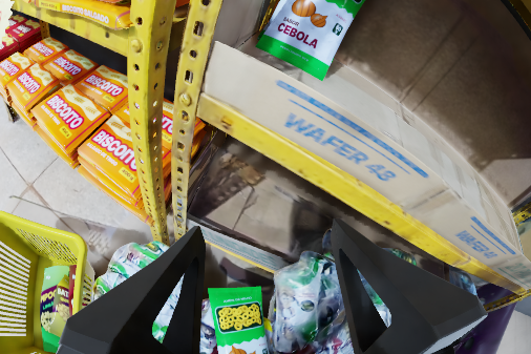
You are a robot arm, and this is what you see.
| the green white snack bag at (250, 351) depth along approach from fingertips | 2 in |
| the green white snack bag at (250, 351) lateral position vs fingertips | left 2 in |
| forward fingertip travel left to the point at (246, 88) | 5 in |
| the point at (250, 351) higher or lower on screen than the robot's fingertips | lower |
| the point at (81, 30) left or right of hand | left |
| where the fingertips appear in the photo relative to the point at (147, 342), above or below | above |
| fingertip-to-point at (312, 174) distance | 6 in |
